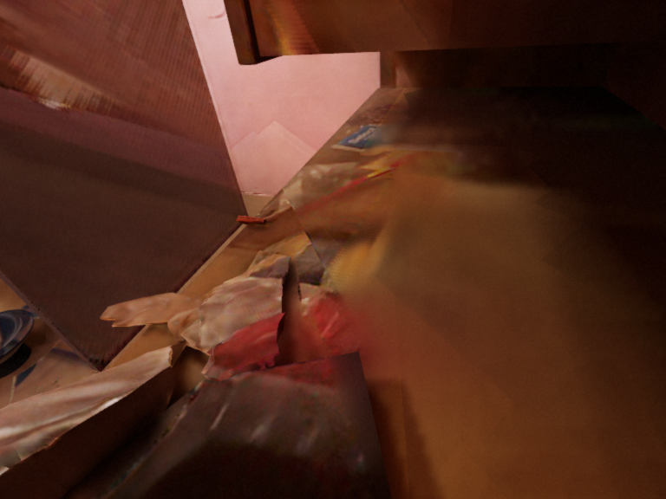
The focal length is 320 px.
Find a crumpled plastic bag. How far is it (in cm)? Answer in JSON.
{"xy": [21, 439], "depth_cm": 10.5}
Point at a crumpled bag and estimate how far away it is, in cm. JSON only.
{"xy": [222, 313], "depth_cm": 18.1}
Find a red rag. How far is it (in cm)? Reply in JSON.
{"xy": [253, 340], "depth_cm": 16.1}
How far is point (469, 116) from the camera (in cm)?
52.4
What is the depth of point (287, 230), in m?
0.29
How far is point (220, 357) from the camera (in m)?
0.15
